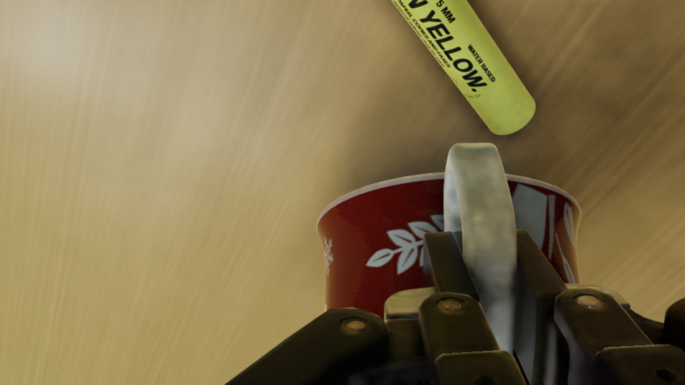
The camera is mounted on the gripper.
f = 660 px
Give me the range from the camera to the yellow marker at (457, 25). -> Seen from the camera, the yellow marker at (457, 25) lies at a depth of 19.2 centimeters.
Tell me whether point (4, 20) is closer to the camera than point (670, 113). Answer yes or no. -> yes
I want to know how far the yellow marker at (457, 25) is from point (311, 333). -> The segment joining the yellow marker at (457, 25) and point (311, 333) has a length of 11.3 centimeters.
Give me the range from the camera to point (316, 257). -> Measured from the camera, point (316, 257) is 28.8 centimeters away.
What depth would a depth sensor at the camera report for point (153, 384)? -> The distance from the camera to point (153, 384) is 35.7 centimeters.
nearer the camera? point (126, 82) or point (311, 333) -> The nearer to the camera, of point (126, 82) and point (311, 333), is point (311, 333).
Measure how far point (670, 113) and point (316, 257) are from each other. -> A straight line from point (670, 113) to point (316, 257) would be 15.0 centimeters long.
